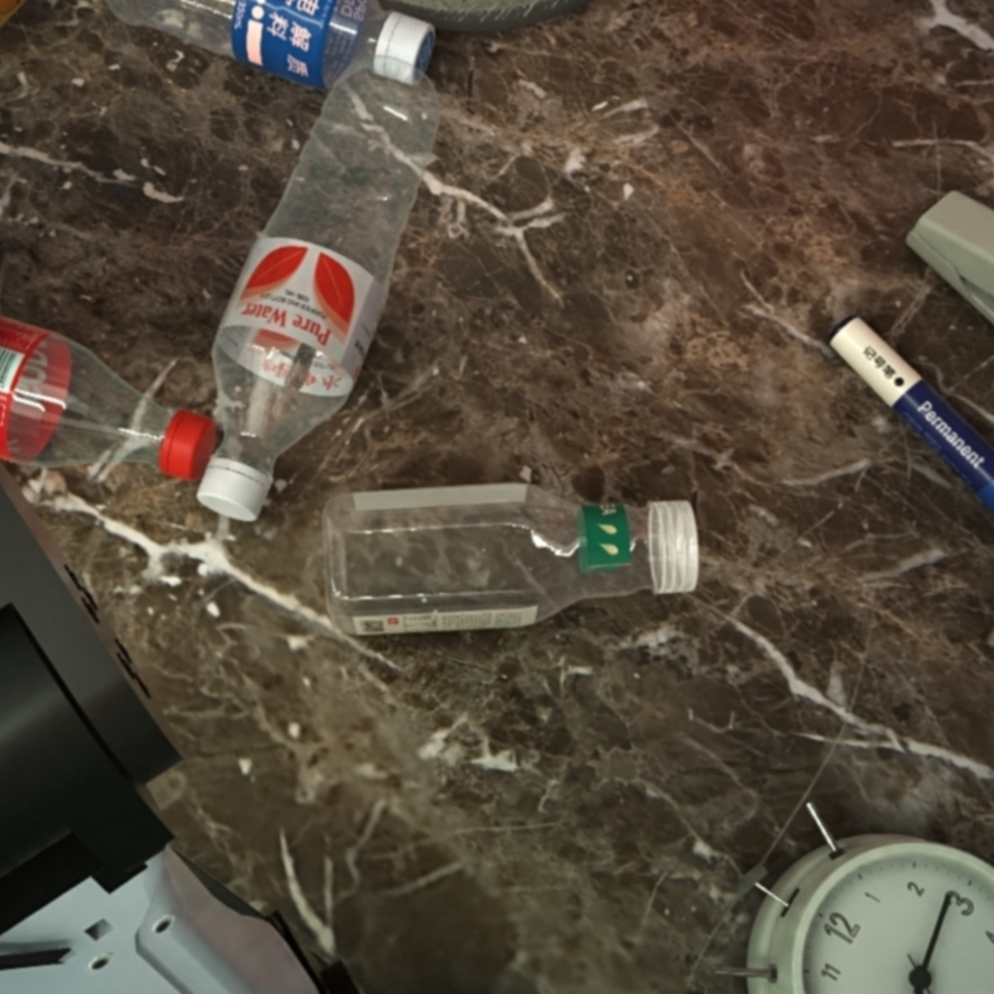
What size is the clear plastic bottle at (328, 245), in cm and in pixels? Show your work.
Physical size ≈ 20.7 cm
Edges: (244, 464), (400, 60)
Size in pixels = √((400 − 244)² + (464 − 60)²) = 433 px
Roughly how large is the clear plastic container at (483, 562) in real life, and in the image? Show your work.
Physical size ≈ 14.6 cm
Edges: (323, 565), (662, 546)
Size in pixels = √((662 − 323)² + (565 − 546)²) = 340 px
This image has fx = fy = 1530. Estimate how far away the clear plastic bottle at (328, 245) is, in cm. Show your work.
Distance = focal length × physical size / size in pixels = 1530 × 20.7 / 433 = 73.1 cm
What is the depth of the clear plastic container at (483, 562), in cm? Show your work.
Distance = focal length × physical size / size in pixels = 1530 × 14.6 / 340 = 65.7 cm
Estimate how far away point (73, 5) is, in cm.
80.2
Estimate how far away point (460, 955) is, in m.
0.650
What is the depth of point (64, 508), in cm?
71.6
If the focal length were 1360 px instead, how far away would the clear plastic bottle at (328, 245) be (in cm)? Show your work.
Distance = focal length × physical size / size in pixels = 1360 × 20.7 / 433 = 65.0 cm
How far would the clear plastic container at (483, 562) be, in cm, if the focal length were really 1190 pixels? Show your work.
Distance = focal length × physical size / size in pixels = 1190 × 14.6 / 340 = 51.1 cm
